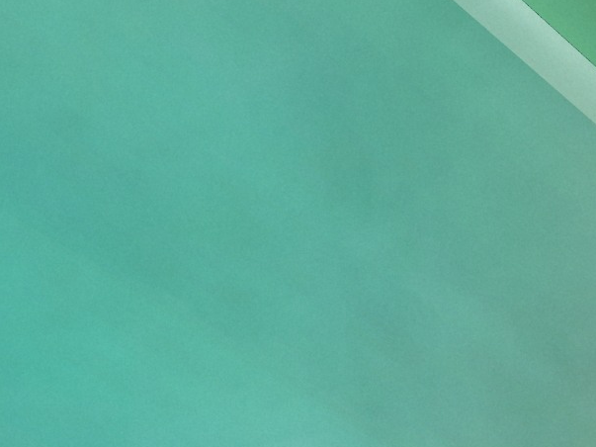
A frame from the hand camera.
distance camera the point at (x=490, y=160)
Answer in centimetres.
17.6 cm
Let me know the depth of the point at (x=445, y=78). Answer in centimetres.
16.7 cm
The point at (x=246, y=110) is less than 7 cm from camera, true? Reply YES or NO.
NO
depth of the point at (x=57, y=210)
Answer in centimetres.
18.0 cm
Is the point at (x=221, y=17) more in the foreground than the point at (x=557, y=325)? Reply YES or NO.
YES
How far away from the viewer does the point at (x=313, y=124) sit in centimetres?
17.1 cm
